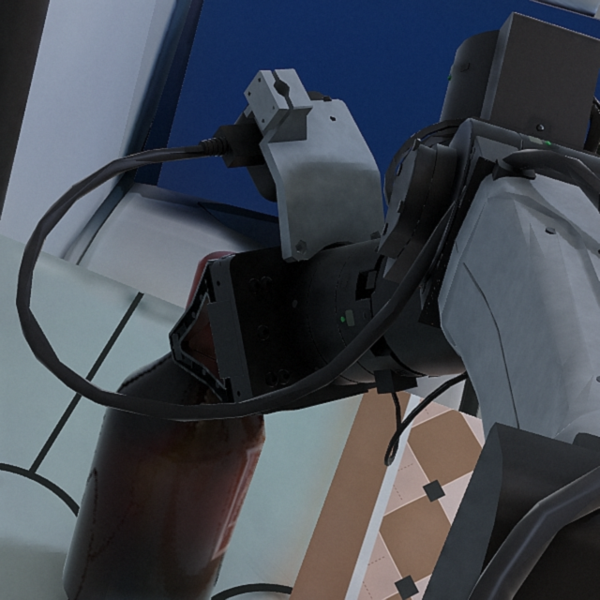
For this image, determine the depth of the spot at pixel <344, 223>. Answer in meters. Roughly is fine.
0.60

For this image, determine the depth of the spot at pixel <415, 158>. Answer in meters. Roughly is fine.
0.46

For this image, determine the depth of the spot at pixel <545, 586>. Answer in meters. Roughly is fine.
0.24

